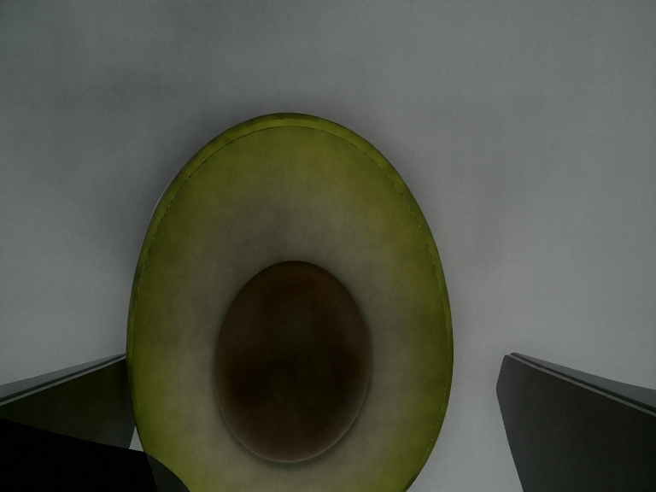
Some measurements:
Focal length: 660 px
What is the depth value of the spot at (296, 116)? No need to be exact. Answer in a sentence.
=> The spot at (296, 116) has a depth from the camera of 5 in.
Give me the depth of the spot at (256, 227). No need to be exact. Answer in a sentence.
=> Relative to the camera, the spot at (256, 227) sits at a depth of 5 in.
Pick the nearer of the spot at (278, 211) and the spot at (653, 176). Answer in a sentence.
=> The spot at (278, 211) and the spot at (653, 176) differ in depth, and the closer of them is the spot at (278, 211).
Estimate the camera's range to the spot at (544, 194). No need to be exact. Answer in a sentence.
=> Along the camera's viewing axis, the spot at (544, 194) is 6 in out.
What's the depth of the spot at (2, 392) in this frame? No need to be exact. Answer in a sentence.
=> The depth at the spot at (2, 392) is 3 in.
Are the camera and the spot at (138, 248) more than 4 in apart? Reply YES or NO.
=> YES
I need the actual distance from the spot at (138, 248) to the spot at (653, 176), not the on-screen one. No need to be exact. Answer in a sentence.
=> The spot at (653, 176) lies at a distance from the spot at (138, 248) of about 5 in.
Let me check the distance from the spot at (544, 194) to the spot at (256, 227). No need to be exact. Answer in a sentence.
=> Measured in 3D, the distance from the spot at (544, 194) to the spot at (256, 227) is 3 in.
